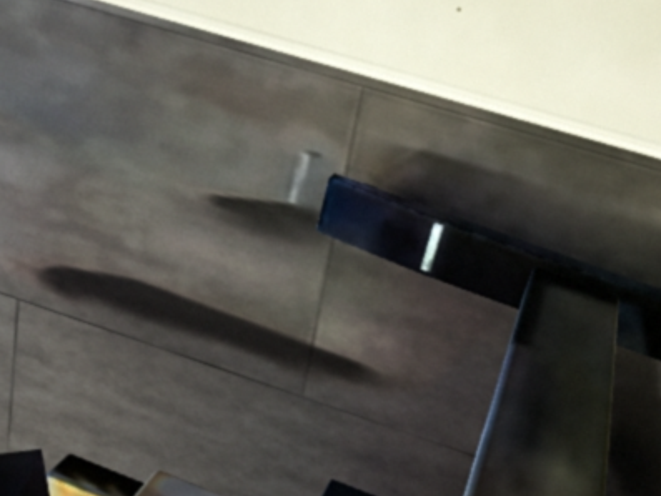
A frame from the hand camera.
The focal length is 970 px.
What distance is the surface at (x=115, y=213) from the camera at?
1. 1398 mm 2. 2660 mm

1

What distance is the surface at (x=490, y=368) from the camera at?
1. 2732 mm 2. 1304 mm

2

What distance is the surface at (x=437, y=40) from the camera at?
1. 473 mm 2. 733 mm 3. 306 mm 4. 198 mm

3

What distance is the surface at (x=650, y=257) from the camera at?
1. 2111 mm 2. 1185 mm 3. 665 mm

2

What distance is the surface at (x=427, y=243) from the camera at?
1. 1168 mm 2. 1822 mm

1

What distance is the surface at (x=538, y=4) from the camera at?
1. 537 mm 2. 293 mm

2

